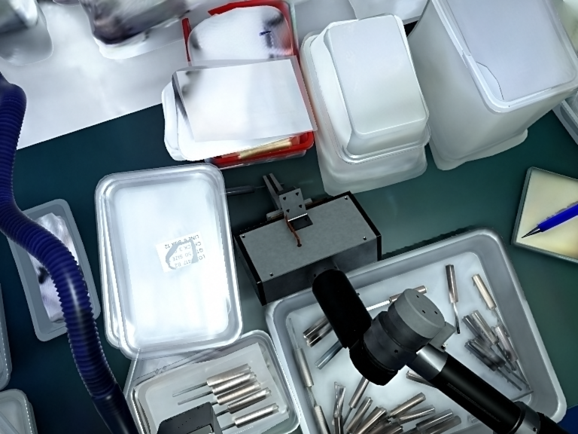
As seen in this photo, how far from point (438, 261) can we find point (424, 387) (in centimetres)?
16.2

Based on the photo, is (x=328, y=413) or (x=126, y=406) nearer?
(x=126, y=406)

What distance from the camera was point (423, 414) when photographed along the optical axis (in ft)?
2.809

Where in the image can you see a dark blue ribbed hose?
(22, 230)

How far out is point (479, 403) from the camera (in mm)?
679

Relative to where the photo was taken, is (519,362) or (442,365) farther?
(519,362)

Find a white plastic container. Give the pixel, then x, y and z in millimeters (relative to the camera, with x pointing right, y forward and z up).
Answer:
(538,48), at (269, 744, 181)

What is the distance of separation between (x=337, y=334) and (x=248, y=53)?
345mm

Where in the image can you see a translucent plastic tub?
[378, 65]

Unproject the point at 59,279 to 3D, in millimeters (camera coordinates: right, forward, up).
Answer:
(-226, 682, -62)

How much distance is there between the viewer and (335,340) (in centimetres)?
88.0

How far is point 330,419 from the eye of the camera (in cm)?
86.2

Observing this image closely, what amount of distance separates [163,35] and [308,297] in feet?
1.266

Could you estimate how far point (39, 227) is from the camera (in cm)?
71.2

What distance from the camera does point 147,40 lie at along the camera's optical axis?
2.926 ft

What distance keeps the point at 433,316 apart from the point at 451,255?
0.252 metres

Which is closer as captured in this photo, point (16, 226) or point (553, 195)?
point (16, 226)

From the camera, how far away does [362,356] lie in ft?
2.237

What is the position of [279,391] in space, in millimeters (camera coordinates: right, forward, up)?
(-11, 774, -195)

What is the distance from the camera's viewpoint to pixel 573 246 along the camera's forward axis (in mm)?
895
